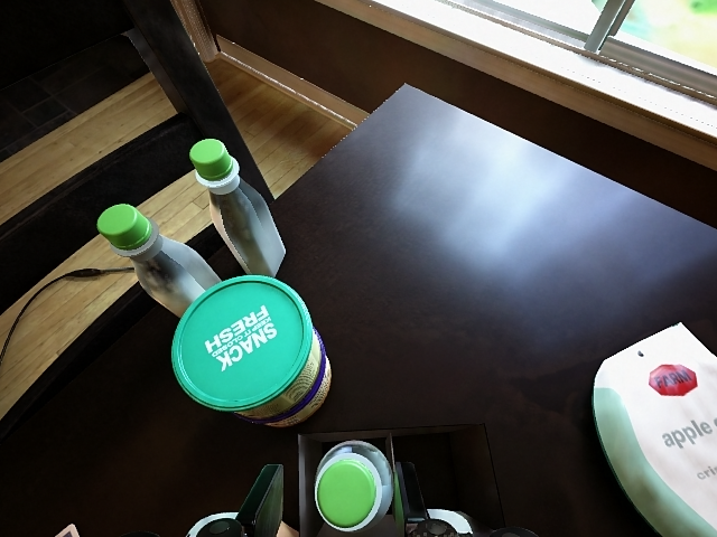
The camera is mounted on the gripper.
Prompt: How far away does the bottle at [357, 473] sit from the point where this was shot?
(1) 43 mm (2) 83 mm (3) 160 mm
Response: 3

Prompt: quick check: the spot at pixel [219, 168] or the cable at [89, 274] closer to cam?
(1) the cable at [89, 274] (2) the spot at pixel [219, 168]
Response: 2

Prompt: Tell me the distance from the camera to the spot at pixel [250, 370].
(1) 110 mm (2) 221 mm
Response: 2

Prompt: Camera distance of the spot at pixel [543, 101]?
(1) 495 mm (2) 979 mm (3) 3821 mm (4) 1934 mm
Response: 2

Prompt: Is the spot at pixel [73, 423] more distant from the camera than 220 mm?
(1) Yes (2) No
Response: 1

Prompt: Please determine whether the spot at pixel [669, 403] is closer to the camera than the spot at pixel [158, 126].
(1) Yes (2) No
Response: 1

